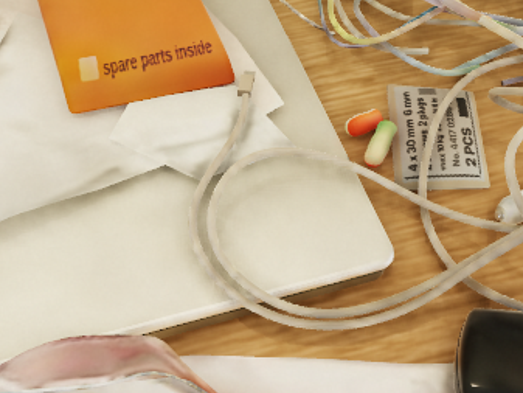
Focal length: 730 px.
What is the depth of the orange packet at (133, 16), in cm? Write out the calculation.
Actual size ≈ 9.5 cm
Opposite edges: (46, 34), (203, 3)
Size in pixels = sqrt((203 - 46)^2 + (34 - 3)^2) = 160 px
Depth = focal length * actual size / size in pixels = 730 * 9.5 / 160 = 43.3 cm
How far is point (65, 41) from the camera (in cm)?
42.5
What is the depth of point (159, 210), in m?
0.379
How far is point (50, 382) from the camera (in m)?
0.290
